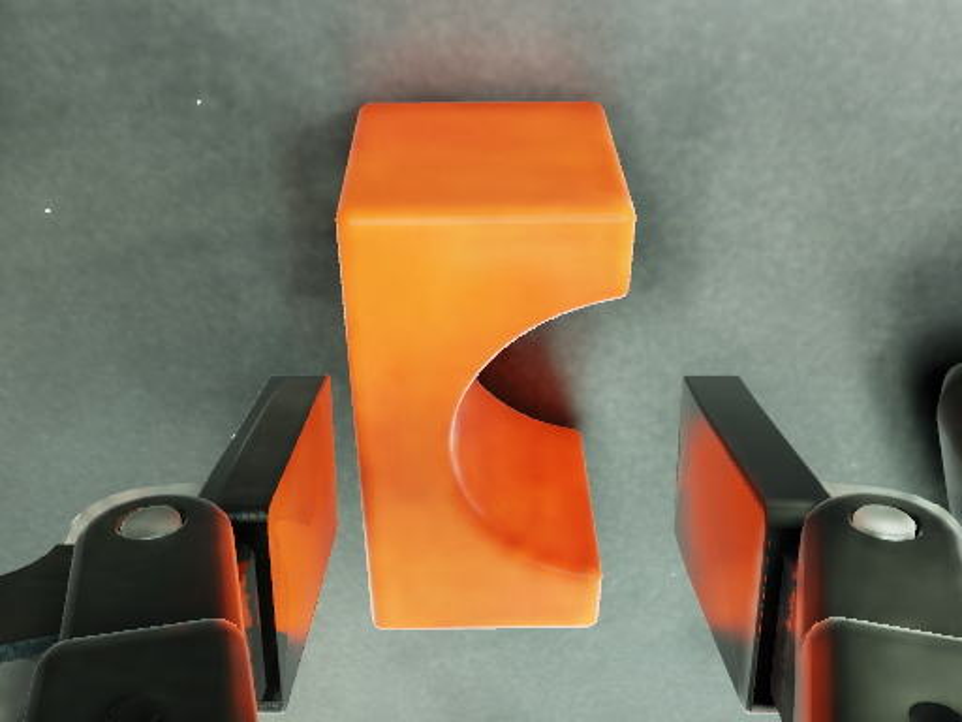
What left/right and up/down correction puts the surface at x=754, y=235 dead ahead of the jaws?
Translate 3.3 centimeters to the right and 2.3 centimeters up.
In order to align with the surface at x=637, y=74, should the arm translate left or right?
Going by the photo, right.
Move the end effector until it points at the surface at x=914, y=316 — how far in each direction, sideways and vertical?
Shift 5.7 centimeters to the right and 1.1 centimeters up.
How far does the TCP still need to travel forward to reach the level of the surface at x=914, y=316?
Around 1.8 centimeters to go.
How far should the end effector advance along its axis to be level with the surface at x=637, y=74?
The surface at x=637, y=74 is 0.8 centimeters ahead.
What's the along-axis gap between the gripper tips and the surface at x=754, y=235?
Around 1.4 centimeters forward.
